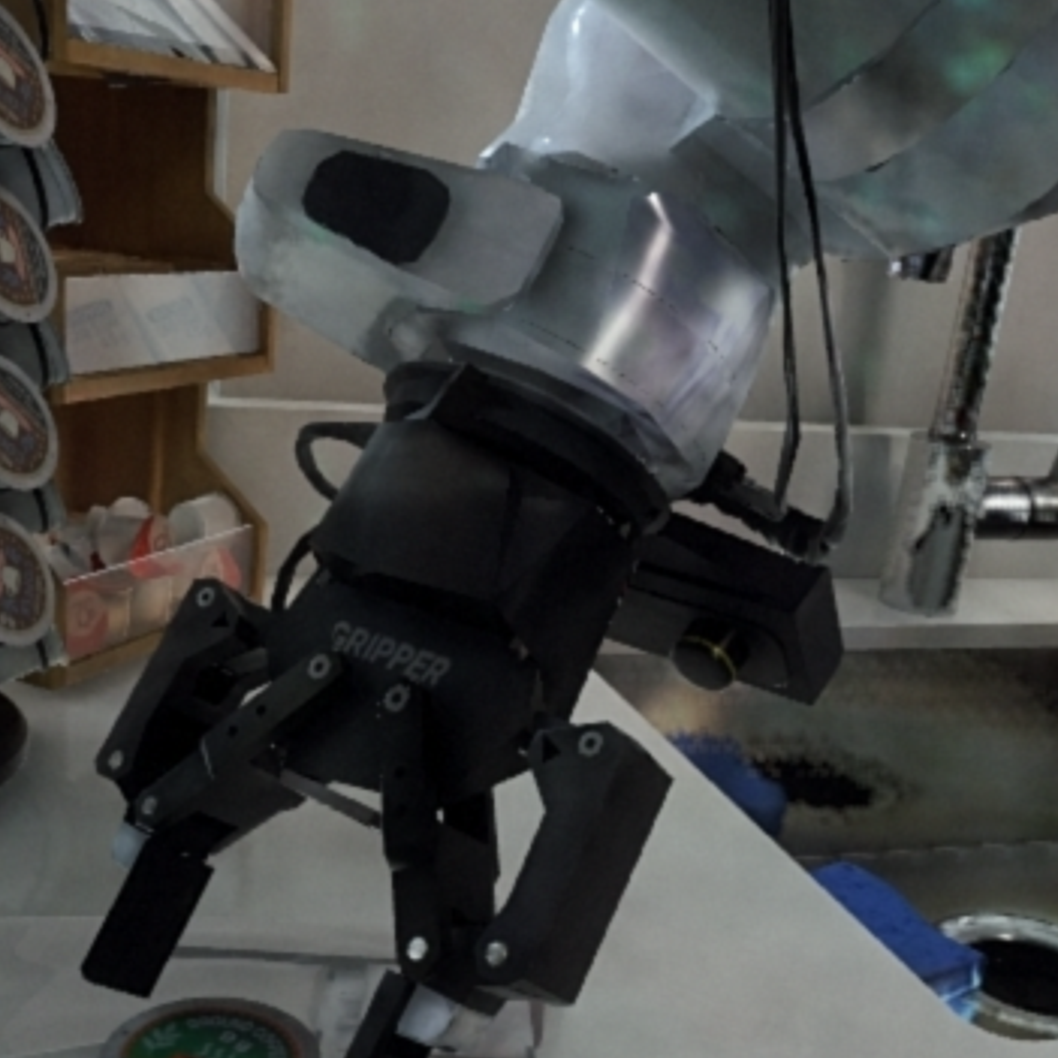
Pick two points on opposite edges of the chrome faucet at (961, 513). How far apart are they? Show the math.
Real size ≈ 11.3 cm
Edges: (941, 617), (975, 443)
Size in the image = √((975 - 941)² + (617 - 443)²) = 177 px
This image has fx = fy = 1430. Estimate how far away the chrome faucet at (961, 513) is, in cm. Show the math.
Depth = focal length × real size / size in the image = 1430 × 11.3 / 177 = 91.3 cm
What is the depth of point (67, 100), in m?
0.749
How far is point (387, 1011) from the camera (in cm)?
30.2
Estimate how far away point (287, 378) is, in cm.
84.6
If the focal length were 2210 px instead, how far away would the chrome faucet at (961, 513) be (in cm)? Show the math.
Depth = focal length × real size / size in the image = 2210 × 11.3 / 177 = 141.1 cm
